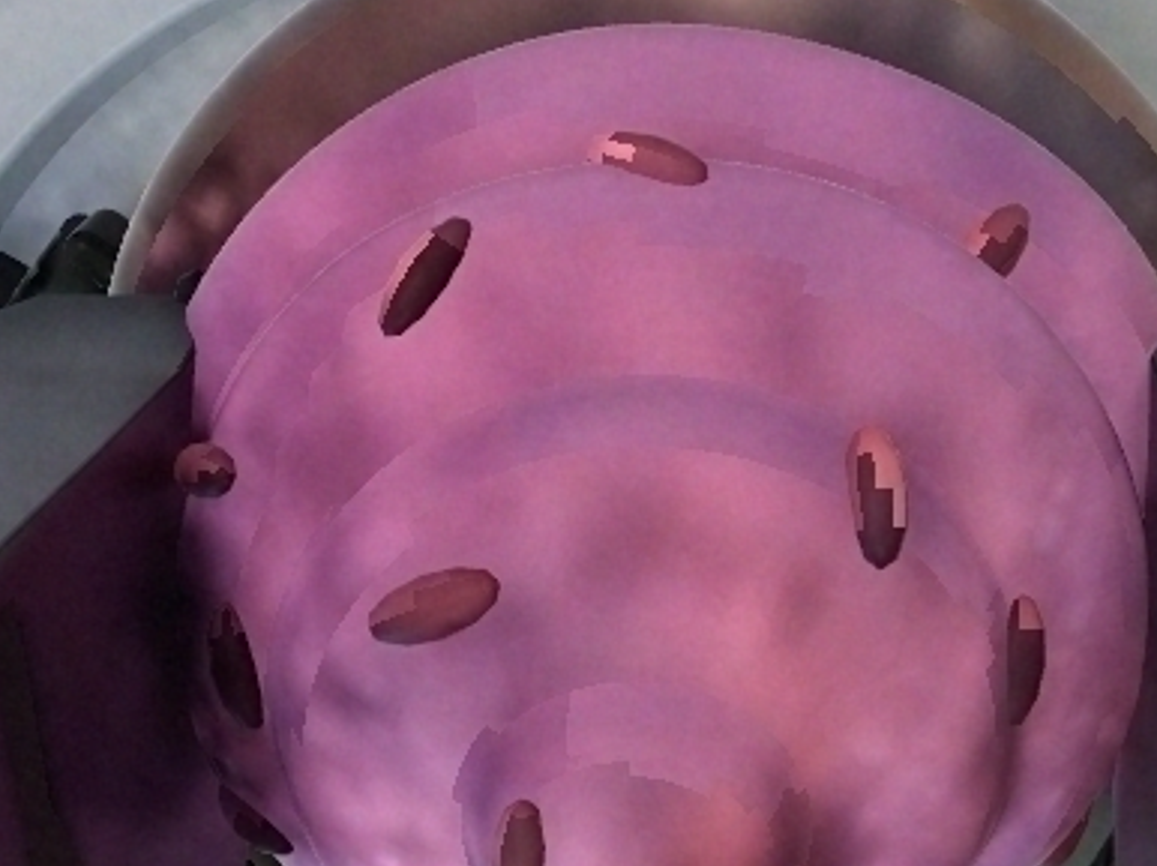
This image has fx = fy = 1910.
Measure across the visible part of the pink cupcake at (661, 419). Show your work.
Actual size ≈ 3.5 cm
Edge pixels: (191, 419), (1148, 419)
Size in pixels = 1148 - 191 = 957 px
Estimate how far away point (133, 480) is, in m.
0.067
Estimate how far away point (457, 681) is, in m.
0.061
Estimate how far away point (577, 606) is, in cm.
6.0
